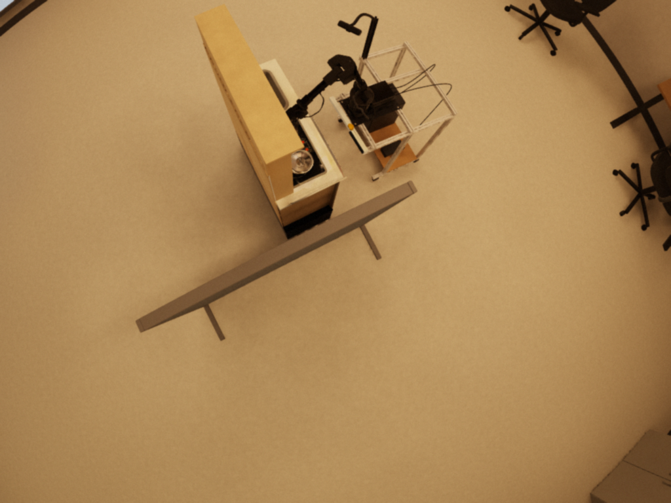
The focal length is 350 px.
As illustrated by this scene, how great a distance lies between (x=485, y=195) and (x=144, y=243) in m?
2.194

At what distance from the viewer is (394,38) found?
2228mm

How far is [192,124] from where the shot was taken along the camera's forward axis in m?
2.008

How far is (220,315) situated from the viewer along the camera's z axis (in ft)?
6.207

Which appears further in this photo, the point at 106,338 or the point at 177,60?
the point at 177,60

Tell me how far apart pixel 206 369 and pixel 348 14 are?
8.762 feet

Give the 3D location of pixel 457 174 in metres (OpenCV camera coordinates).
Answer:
(0.799, -0.503, 2.134)

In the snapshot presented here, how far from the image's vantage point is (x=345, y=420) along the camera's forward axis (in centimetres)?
188.5

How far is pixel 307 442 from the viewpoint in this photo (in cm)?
184.8

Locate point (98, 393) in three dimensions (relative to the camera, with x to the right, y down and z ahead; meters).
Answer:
(-1.528, 0.915, 1.744)

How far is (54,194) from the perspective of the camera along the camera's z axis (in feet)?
6.090

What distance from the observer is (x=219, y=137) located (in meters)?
2.014

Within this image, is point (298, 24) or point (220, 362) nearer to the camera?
point (220, 362)

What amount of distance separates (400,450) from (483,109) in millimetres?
2399

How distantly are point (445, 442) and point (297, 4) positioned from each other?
3299 millimetres

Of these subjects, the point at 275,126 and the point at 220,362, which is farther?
the point at 220,362

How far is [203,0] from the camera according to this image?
2135mm

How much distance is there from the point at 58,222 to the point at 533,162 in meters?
3.404

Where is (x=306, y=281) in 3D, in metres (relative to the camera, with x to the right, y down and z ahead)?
(-0.162, 0.173, 1.962)

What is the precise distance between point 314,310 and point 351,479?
1114 millimetres

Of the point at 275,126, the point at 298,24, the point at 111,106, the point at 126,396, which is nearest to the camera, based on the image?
the point at 275,126

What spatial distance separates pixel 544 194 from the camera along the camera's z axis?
2193 mm

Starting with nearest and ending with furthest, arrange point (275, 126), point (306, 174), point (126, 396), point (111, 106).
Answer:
point (275, 126) → point (306, 174) → point (126, 396) → point (111, 106)
